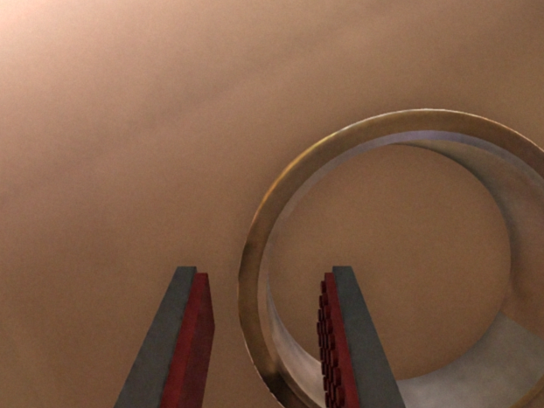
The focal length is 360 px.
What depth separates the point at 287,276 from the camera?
110 millimetres

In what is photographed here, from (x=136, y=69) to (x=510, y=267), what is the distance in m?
0.125

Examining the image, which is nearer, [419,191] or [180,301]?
[180,301]

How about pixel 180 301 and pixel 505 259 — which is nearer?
pixel 180 301

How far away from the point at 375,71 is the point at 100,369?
0.123 m

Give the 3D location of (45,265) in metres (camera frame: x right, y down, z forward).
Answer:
(-0.069, 0.018, 0.110)

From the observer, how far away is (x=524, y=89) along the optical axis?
10.3 centimetres

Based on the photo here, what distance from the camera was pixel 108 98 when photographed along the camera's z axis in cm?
10.4

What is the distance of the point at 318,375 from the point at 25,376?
91 mm

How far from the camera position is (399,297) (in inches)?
4.35

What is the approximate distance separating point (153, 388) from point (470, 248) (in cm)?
9.4

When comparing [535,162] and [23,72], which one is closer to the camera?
[535,162]

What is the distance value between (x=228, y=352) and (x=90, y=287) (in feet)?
0.154

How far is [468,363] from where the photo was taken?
0.107 metres

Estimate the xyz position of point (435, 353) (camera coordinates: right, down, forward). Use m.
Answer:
(0.051, 0.047, 0.112)

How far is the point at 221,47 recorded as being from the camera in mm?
102

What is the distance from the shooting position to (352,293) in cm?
8.2

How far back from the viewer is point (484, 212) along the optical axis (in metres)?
0.107

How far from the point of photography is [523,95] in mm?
103

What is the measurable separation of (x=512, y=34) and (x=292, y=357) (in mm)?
109

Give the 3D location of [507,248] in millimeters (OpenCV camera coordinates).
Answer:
(71, 13, 108)
